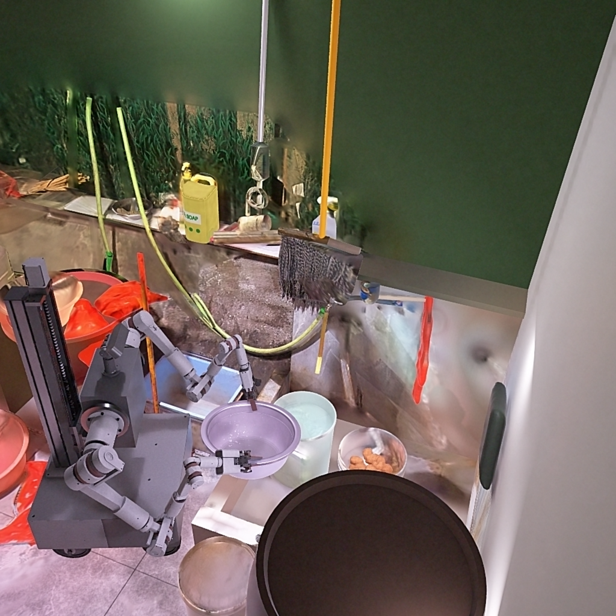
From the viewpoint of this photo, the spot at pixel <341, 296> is two hundred sixty-six centimetres away.
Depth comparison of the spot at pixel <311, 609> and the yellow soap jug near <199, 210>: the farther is the yellow soap jug near <199, 210>.
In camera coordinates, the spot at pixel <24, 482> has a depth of two hundred eighty-nine centimetres.
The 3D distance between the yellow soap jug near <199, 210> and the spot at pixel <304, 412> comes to one hundred four centimetres.
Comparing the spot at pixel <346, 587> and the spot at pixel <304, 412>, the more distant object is the spot at pixel <304, 412>.
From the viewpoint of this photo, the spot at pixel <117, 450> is two hundred sixty centimetres away.
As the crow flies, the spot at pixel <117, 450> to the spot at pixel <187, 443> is thirty centimetres.
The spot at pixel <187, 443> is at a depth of two hundred seventy centimetres.
